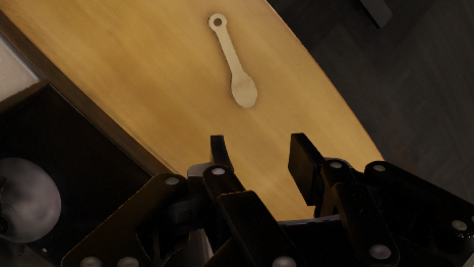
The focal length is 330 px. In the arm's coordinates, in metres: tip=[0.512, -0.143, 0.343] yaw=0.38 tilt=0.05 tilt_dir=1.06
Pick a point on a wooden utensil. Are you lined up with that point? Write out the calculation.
Wooden utensil: at (244, 87)
Going straight down, the gripper lands at: (202, 62)
Error right in the picture ≈ 0.064 m
Error up in the picture ≈ -0.039 m
Picture right, in the arm's axes = (cos(yaw), sin(yaw)) = (cos(0.38), sin(0.38)) = (0.929, 0.371)
Picture up, in the arm's axes = (-sin(yaw), cos(yaw)) = (-0.371, 0.929)
Move = error right * picture right + error up * picture up = 0.064 * (0.929, 0.371) + (-0.039) * (-0.371, 0.929) = (0.074, -0.012) m
Goal = tip + move = (0.512, -0.143) + (0.074, -0.012) = (0.586, -0.155) m
Length of the move = sqrt(0.074^2 + (-0.012)^2) = 0.075 m
Lined up (within 0.02 m)? 0.075 >= 0.02, so no
